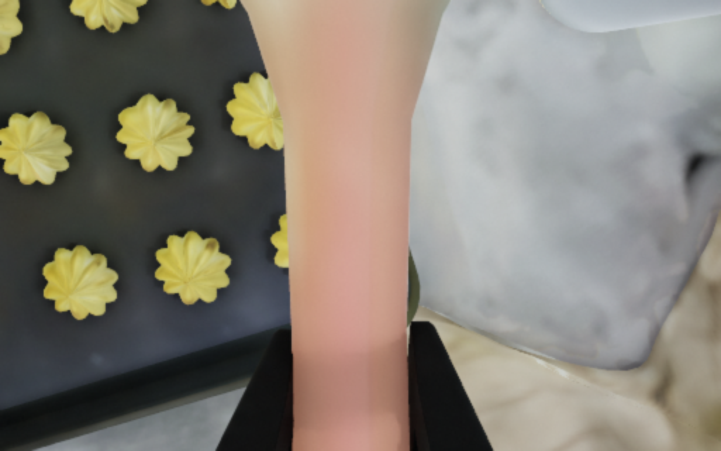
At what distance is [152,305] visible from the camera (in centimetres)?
37.5

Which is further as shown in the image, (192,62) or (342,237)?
(192,62)

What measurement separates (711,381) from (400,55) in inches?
12.74

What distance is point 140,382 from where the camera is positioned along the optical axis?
38.0 cm

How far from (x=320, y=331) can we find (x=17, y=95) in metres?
0.298

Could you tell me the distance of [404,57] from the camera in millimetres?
102

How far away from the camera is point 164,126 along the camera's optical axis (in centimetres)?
34.4

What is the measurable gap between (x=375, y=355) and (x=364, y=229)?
18 mm

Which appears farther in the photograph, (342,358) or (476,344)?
(476,344)

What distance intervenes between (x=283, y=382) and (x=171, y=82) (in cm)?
27.5

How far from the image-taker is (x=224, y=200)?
0.366 meters

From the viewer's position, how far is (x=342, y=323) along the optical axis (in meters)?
0.108

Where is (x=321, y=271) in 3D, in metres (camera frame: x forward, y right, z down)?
(0.106, -0.005, 0.006)

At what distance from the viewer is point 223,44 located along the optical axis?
352mm

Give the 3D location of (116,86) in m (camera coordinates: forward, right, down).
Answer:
(0.355, -0.110, -0.063)

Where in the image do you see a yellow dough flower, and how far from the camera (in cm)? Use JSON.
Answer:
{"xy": [196, 261], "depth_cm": 35.5}

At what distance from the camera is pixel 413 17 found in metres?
0.101

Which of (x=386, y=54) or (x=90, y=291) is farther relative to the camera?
(x=90, y=291)
